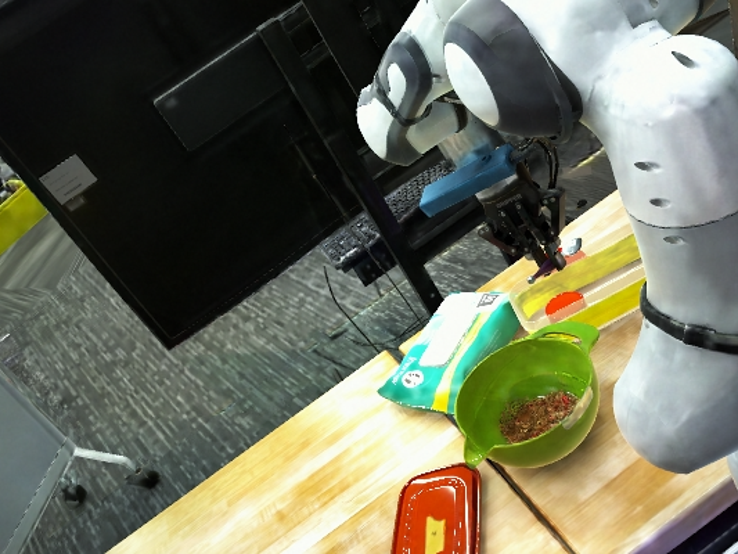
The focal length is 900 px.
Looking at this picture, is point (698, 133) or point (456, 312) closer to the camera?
point (698, 133)

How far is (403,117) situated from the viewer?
916 millimetres

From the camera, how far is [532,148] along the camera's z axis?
1022mm

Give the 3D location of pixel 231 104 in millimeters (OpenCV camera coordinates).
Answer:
(-310, -390, 2046)

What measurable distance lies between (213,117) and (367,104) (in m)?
1.120

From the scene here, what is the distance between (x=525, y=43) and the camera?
597 millimetres

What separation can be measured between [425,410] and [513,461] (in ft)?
0.790

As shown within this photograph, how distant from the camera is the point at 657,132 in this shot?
580mm

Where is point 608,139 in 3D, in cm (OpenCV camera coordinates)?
(16.6, -9.6, 62.1)

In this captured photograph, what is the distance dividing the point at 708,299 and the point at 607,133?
147 millimetres

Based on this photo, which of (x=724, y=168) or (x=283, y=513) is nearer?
(x=724, y=168)

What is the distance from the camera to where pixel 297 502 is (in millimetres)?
1314

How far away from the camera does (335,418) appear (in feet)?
4.669

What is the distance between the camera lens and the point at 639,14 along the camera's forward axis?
0.606 m

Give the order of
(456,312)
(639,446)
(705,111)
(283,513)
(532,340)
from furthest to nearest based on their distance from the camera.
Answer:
(456,312) > (283,513) > (532,340) > (639,446) > (705,111)

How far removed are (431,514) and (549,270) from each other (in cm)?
34.6

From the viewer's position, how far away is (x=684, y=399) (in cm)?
69.6
